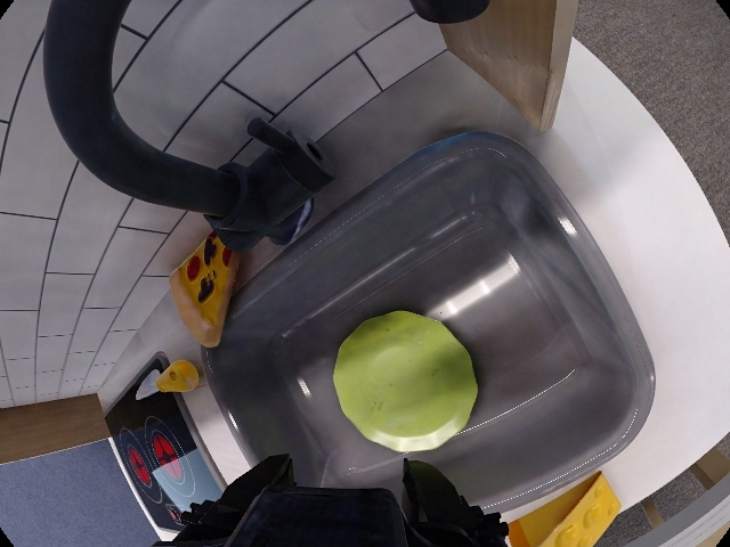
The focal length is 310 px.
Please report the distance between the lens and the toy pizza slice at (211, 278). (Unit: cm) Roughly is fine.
17 centimetres
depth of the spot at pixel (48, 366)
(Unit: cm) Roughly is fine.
18 centimetres
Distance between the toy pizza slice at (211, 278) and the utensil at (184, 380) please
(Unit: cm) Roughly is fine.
8 centimetres
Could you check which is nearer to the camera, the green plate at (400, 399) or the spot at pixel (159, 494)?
The green plate at (400, 399)
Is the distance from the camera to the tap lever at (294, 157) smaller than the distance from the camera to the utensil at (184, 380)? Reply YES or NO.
YES
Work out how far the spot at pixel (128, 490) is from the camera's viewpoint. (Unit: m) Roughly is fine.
0.56 metres
